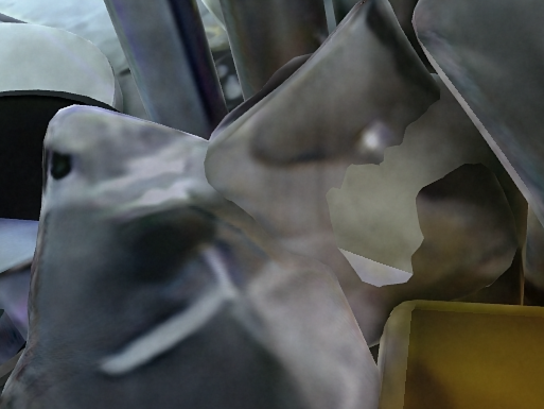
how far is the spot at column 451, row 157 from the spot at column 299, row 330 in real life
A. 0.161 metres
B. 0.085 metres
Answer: B
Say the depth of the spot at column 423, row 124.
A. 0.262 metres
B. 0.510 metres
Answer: A
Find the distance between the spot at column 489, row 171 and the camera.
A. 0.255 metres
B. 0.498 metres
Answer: A
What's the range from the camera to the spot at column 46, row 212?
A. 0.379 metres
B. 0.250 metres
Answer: B
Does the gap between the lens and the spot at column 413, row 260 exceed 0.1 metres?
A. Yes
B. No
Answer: A
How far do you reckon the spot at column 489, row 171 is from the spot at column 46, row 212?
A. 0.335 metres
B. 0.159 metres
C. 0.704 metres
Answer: B
